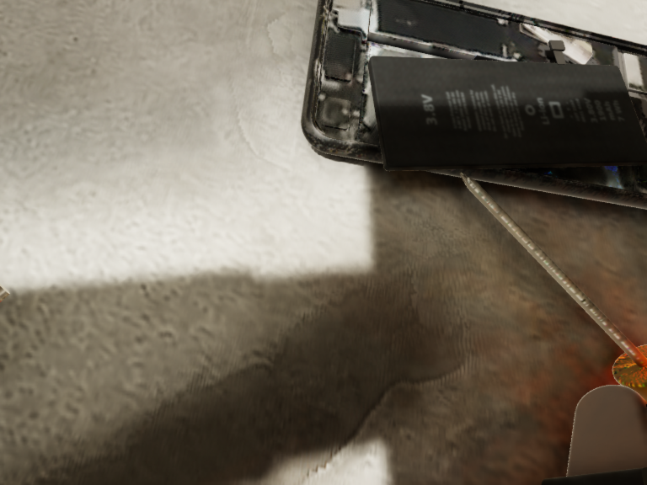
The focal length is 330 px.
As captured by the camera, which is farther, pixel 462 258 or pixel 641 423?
pixel 462 258

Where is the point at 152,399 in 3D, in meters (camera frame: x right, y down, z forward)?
(-0.042, 0.039, 0.082)

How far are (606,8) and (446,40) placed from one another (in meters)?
0.086

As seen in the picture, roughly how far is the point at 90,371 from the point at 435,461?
0.301ft

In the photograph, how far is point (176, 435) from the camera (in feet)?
0.267

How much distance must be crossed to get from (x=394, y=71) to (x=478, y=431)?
10.8 cm

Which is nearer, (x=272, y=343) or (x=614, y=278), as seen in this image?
(x=272, y=343)

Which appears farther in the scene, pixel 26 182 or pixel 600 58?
pixel 600 58

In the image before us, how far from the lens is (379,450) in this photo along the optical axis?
87 mm

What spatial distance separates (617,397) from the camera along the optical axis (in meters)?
0.081

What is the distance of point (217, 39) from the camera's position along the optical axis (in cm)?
10.8

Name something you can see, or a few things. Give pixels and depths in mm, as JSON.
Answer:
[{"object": "yellow screwdriver", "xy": [632, 365], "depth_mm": 96}, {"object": "black phone battery", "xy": [473, 97], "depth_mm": 105}]

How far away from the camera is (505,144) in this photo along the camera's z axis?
10.2 centimetres

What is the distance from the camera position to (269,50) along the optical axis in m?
0.110

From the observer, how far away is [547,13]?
0.439ft

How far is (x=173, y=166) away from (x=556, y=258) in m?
0.124

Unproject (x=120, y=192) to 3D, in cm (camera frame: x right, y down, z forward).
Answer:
(-5.7, -1.4, 9.3)

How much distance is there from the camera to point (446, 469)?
0.089m
